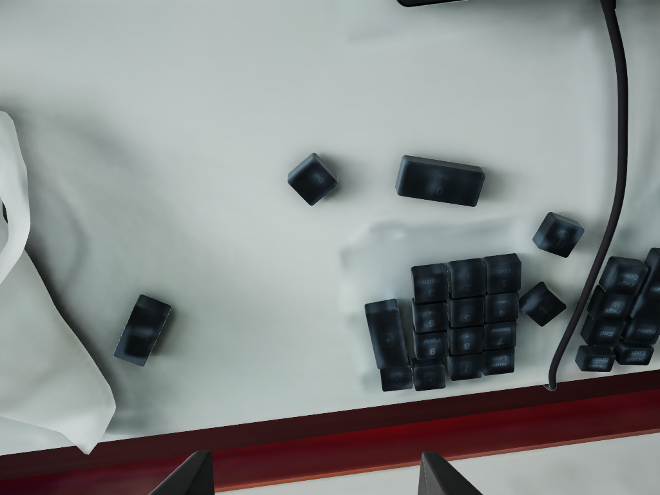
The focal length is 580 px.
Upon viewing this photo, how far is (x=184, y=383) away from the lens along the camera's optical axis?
0.990 feet

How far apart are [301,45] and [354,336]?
0.14 metres

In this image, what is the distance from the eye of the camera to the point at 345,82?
0.23 metres

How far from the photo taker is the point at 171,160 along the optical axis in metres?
0.24

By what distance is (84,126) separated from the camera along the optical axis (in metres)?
0.24

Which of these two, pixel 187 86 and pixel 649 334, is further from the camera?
pixel 649 334

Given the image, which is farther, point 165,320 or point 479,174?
point 165,320

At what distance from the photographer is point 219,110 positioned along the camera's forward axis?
0.773 ft

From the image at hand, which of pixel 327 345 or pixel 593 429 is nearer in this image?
pixel 327 345

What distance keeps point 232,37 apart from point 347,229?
0.09 m

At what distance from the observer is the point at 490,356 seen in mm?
285

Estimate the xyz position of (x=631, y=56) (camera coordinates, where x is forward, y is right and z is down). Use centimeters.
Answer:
(22.9, 11.9, -7.6)

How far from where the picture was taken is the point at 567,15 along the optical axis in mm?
221

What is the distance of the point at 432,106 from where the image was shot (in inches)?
9.31

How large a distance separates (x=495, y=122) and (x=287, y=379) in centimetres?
16.3

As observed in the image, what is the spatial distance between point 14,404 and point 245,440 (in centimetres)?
109.9

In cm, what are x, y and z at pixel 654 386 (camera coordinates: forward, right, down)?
(127.8, 71.8, 30.7)
